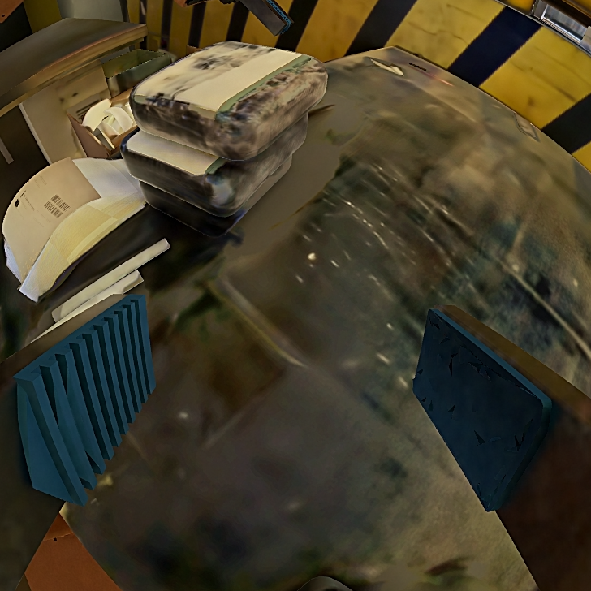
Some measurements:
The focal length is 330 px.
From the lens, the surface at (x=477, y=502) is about 23.6 cm away.
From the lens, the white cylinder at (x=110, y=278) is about 30.9 cm away.
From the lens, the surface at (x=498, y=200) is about 43.6 cm away.
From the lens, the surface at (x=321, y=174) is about 41.6 cm away.
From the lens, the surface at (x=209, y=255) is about 34.2 cm away.
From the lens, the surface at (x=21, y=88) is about 66.3 cm away.
